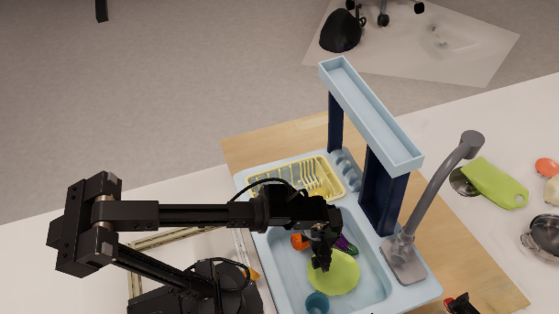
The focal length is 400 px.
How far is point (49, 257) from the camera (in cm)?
83.7
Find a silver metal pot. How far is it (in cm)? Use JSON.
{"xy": [558, 243], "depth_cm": 79.1}
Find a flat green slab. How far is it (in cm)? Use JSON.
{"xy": [483, 177], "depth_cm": 88.7}
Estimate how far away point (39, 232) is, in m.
0.874
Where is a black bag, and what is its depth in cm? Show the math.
Location: (344, 31)
Edge pixels: (325, 21), (361, 33)
Size in the image = √((361 − 325)² + (33 − 21)²) = 38 px
Real size ≈ 22.9 cm
Depth = focal length × real size ÷ size in the image = 400 × 22.9 ÷ 38 = 241.1 cm
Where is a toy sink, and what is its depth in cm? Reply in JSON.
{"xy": [400, 268], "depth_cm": 61.6}
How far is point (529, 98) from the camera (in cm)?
103.0
